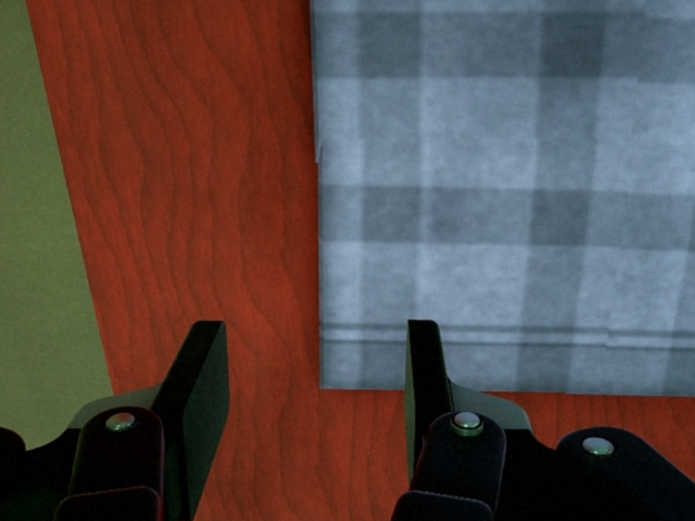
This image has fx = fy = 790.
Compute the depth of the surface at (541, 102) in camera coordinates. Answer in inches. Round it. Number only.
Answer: 7
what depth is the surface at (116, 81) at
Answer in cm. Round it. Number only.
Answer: 18
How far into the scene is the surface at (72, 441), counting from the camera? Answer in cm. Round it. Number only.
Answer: 13
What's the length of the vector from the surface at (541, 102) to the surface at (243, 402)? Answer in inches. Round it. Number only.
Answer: 4
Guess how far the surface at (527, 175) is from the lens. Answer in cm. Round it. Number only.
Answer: 18
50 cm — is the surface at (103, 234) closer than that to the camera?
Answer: yes
